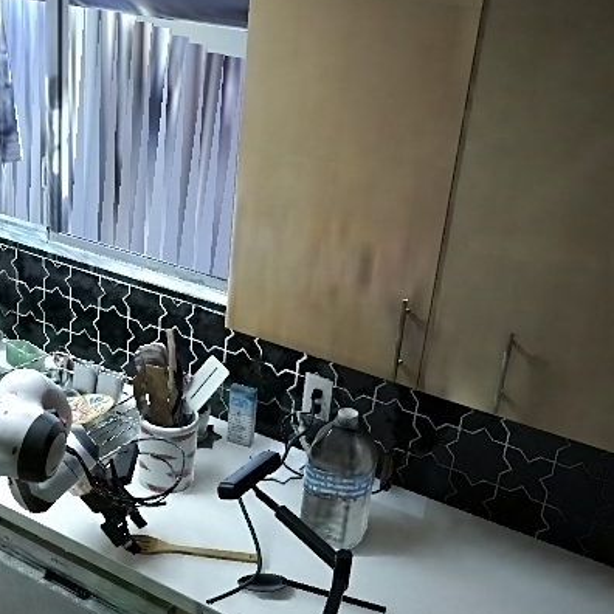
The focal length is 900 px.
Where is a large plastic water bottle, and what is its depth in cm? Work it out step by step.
Pixel: (331, 510)
Edges: (304, 477), (371, 487)
Span in pixels = √((371 − 304)² + (487 − 477)²) = 68 px
Physical span ≈ 14.8 cm
Depth = focal length × physical span ÷ span in pixels = 900 × 14.8 ÷ 68 = 195.9 cm
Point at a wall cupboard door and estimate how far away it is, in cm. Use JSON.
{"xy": [366, 180], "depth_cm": 168.3}
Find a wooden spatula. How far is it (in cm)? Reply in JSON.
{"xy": [157, 394], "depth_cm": 209.6}
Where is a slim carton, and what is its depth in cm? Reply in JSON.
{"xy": [238, 393], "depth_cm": 229.2}
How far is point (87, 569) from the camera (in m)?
1.959
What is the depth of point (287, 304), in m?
1.860
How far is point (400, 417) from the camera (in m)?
2.156
